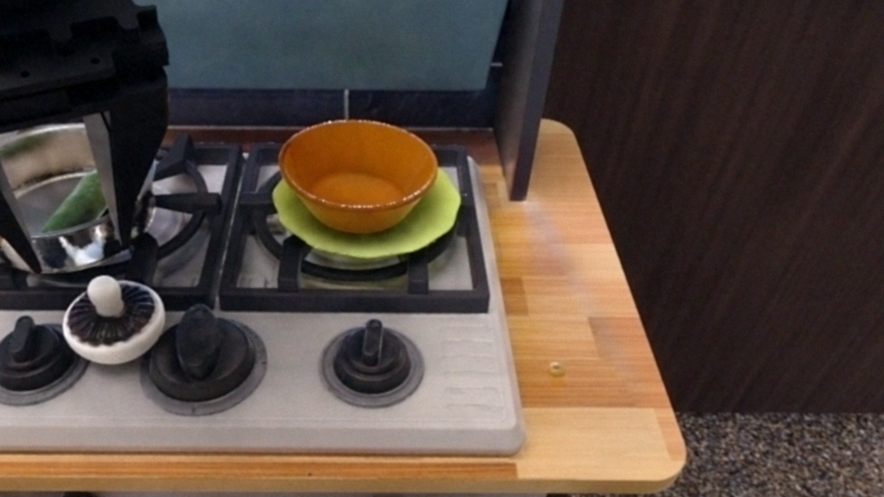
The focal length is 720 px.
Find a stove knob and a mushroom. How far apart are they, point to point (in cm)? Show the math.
Stove knob: at (182, 353), depth ≈ 31.5 cm
Mushroom: at (113, 337), depth ≈ 32.1 cm
Difference in the image plane ≈ 3.3 cm
Depth difference = 32.1 − 31.5 = 0.6 cm
Straight-line distance = √(difference in the image plane² + depth difference²) = √(3.3² + 0.6²) = 3.4 cm
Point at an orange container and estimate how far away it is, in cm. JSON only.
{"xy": [389, 175], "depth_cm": 39.6}
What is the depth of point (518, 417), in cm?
32.1
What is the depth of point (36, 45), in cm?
21.5
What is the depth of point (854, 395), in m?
0.96
